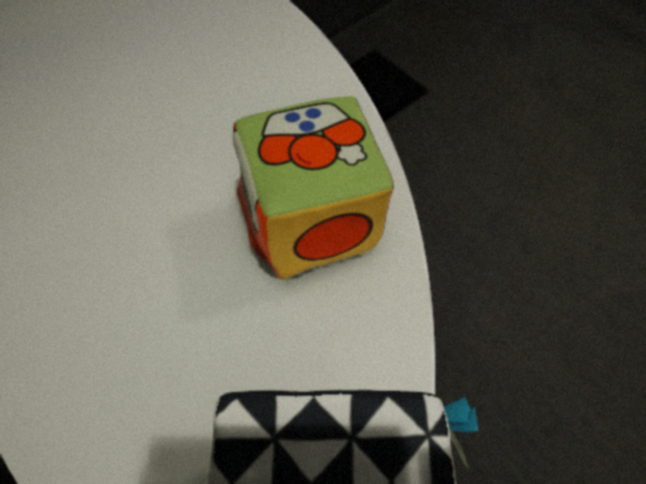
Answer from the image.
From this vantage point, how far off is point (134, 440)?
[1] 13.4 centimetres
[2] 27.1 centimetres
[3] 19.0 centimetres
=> [2] 27.1 centimetres
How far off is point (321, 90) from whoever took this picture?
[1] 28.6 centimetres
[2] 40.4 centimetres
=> [2] 40.4 centimetres
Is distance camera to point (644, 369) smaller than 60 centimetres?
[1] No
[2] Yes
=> [1] No
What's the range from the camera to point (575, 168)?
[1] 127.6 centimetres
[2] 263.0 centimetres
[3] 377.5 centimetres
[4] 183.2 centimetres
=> [1] 127.6 centimetres
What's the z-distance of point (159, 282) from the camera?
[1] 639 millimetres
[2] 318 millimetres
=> [2] 318 millimetres
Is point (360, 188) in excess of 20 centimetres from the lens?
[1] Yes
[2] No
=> [1] Yes
